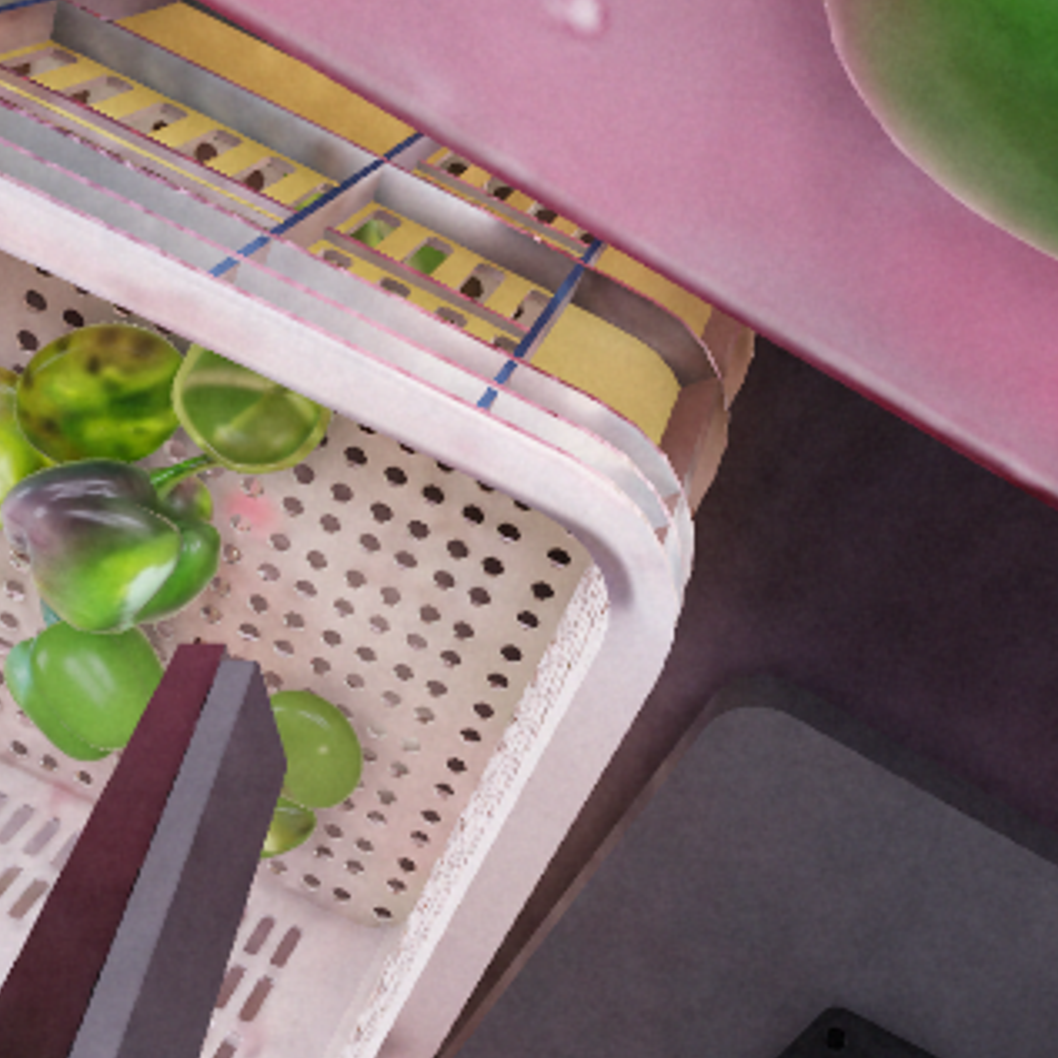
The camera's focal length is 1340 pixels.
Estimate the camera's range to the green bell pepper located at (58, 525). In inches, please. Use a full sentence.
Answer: The green bell pepper located at (58, 525) appears at a camera distance of 22.9in.
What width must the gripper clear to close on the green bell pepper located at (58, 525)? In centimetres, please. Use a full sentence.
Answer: The estimated width of the green bell pepper located at (58, 525) is 9.2cm.
